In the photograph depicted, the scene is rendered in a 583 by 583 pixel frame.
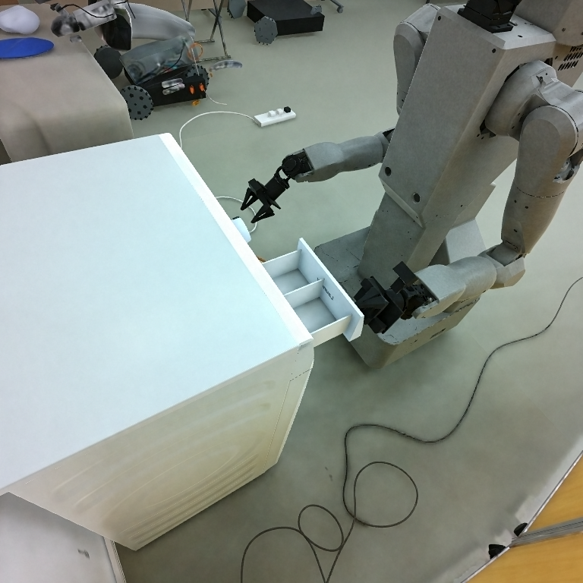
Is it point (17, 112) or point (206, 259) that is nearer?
point (206, 259)

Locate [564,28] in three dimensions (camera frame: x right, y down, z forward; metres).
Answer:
(0.542, -0.522, 0.790)

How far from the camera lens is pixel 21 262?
0.633 meters

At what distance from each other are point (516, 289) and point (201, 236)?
1730mm

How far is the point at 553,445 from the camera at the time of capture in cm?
146.5

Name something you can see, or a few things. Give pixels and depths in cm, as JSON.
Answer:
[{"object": "white washing machine", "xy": [161, 432], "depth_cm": 58.1}]

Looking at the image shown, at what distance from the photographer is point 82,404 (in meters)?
0.514

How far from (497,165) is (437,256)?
384mm

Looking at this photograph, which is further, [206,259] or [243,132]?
[243,132]

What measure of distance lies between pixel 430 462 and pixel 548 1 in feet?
4.274

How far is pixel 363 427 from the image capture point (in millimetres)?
1418

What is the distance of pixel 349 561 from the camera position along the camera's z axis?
1.172 m

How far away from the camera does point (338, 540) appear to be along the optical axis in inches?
47.28

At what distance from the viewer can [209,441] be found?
0.724 m

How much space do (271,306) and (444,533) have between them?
1.079 meters

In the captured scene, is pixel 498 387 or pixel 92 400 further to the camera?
pixel 498 387

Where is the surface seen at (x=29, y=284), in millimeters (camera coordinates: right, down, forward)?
(-403, -11, 611)

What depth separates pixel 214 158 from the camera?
222.8 centimetres
